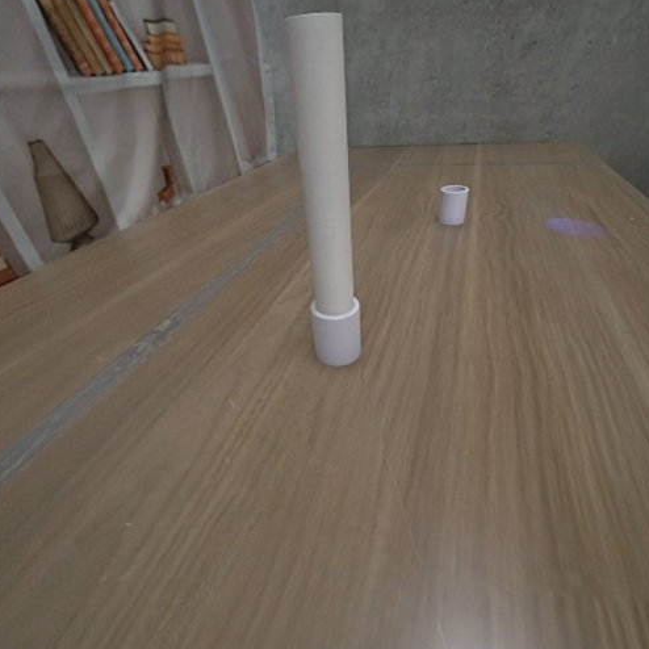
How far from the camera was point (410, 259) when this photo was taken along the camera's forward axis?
380mm

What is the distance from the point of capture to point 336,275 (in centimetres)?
21.0

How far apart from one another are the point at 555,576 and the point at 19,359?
0.380 metres

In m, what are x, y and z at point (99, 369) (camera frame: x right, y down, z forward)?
(-0.172, 0.035, 0.268)

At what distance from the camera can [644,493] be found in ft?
0.528

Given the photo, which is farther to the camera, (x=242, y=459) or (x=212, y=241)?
(x=212, y=241)

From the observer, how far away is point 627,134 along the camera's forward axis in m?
0.778

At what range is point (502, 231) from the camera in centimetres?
42.1

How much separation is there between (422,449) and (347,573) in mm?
71

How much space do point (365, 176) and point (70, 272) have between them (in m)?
0.536

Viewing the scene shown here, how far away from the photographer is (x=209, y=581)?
0.483ft

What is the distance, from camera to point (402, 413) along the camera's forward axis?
21.0 cm

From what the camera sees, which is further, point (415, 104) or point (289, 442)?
point (415, 104)

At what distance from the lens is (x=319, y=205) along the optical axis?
7.34 inches

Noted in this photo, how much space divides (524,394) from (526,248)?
0.228m

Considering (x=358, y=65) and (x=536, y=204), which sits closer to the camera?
(x=536, y=204)

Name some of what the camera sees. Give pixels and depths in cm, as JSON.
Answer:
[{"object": "white connector", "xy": [451, 200], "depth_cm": 43.1}, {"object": "pipe", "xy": [319, 88], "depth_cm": 15.6}]

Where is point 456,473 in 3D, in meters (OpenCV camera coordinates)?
(0.067, 0.075, 0.176)
